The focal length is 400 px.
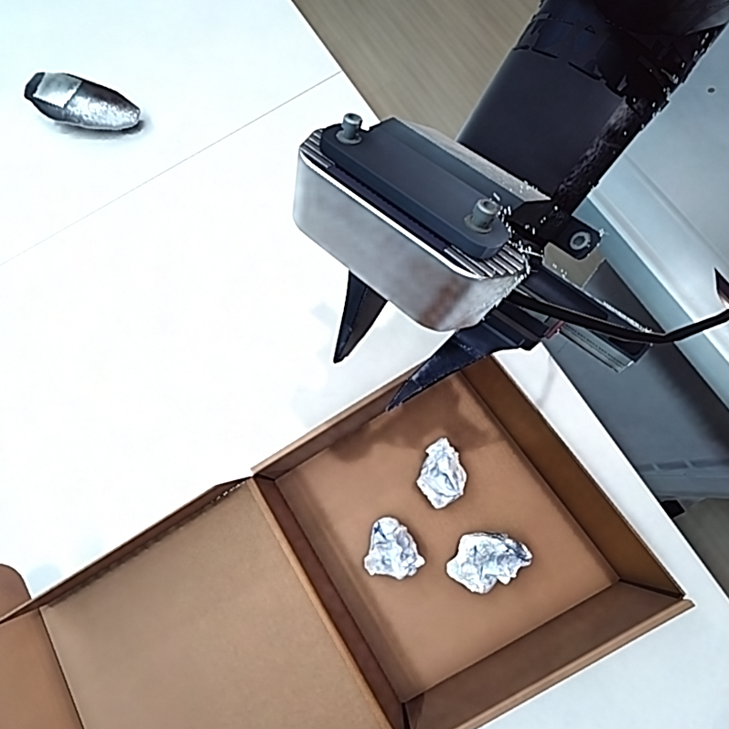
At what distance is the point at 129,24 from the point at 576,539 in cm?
72.2

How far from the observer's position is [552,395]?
1.161 feet

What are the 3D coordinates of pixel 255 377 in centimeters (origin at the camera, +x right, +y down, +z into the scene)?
(-10.4, 1.6, 35.2)

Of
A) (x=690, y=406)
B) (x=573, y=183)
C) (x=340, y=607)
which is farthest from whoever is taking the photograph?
(x=690, y=406)

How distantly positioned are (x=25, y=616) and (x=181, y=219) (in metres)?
0.382

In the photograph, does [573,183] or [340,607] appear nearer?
[573,183]

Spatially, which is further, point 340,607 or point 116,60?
point 116,60

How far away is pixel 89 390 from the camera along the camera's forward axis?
34.1 centimetres

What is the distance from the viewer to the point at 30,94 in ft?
1.425

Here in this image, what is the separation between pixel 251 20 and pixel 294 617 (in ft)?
2.025

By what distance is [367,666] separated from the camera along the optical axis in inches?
9.21

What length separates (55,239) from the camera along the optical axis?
404 millimetres

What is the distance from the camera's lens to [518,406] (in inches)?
11.87

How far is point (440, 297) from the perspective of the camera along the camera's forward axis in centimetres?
12.2

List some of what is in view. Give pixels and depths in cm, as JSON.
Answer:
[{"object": "crumpled paper ball", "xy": [472, 561], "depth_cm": 28.6}, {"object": "white paper ball", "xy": [402, 554], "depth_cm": 27.5}]

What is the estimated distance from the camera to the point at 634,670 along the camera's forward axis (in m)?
0.280

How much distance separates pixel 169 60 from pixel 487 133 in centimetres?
48.9

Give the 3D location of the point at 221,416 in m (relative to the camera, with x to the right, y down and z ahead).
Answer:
(-0.132, 0.050, 0.337)
